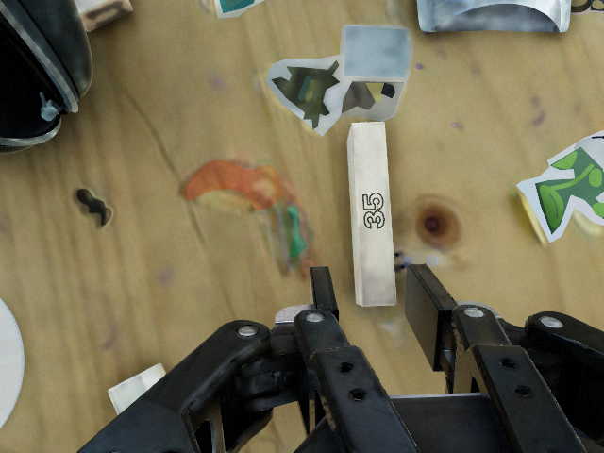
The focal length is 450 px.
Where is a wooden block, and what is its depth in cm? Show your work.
Pixel: (373, 204)
Edge pixels: (366, 122), (376, 305)
Size in the image = sqrt((376 - 366)^2 + (305 - 122)^2) = 183 px
True size: about 7.5 cm
Distance from the camera = focal length * true size / size in the image = 450 * 7.5 / 183 = 18.4 cm
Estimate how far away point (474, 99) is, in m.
0.213
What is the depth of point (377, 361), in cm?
19.8
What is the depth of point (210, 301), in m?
0.203
